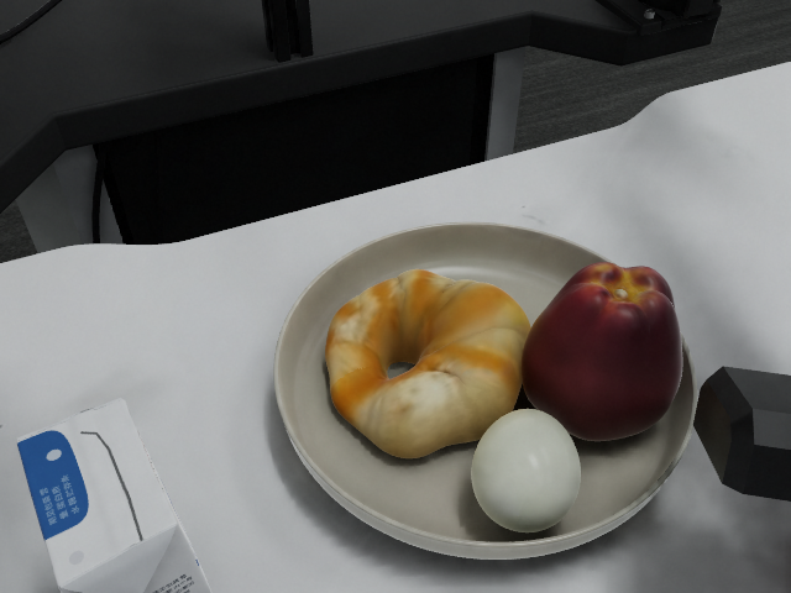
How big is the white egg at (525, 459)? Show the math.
Actual size ≈ 5.3 cm
Endpoints: (525, 409), (525, 532)
Size in the image = 532 - 409 = 123 px
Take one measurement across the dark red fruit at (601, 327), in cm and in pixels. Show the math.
Actual size ≈ 8.5 cm
Endpoints: (601, 261), (601, 441)
Size in the image = 441 - 261 = 180 px
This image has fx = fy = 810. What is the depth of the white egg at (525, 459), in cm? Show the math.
Distance = focal length × actual size / size in the image = 810 × 5.3 / 123 = 34.9 cm
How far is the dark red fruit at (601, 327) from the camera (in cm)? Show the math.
Distance = focal length × actual size / size in the image = 810 × 8.5 / 180 = 38.2 cm
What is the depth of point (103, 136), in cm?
61.0
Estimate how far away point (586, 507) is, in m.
0.373
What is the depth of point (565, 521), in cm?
36.7
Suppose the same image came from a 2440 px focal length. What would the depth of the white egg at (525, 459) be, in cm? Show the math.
Distance = focal length × actual size / size in the image = 2440 × 5.3 / 123 = 105.1 cm
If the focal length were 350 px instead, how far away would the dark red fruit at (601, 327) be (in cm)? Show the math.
Distance = focal length × actual size / size in the image = 350 × 8.5 / 180 = 16.5 cm
